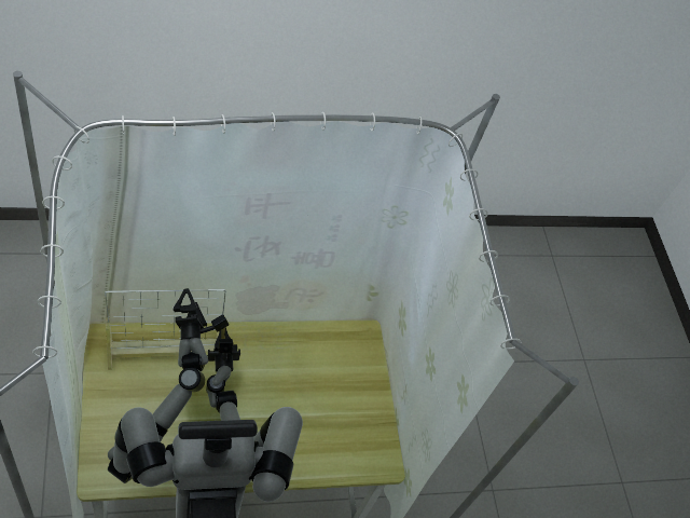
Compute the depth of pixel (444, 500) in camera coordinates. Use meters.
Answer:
Pixel (444, 500) lies at roughly 3.53 m from the camera.
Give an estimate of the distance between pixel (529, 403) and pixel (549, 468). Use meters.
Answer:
Between pixel (529, 403) and pixel (549, 468), the distance is 0.31 m.
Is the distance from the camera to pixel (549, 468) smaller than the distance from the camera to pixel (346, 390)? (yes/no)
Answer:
no
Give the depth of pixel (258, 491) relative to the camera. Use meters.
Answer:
Seen from the camera, pixel (258, 491) lies at a depth of 2.06 m.
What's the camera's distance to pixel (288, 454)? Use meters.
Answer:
Looking through the camera, pixel (288, 454) is about 2.12 m away.
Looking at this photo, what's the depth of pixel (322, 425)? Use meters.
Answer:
The camera depth at pixel (322, 425) is 2.81 m.
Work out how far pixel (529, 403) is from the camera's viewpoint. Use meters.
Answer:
The camera sees pixel (529, 403) at a depth of 3.86 m.
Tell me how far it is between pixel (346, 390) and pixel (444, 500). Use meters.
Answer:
A straight line from pixel (346, 390) to pixel (444, 500) would be 0.93 m long.
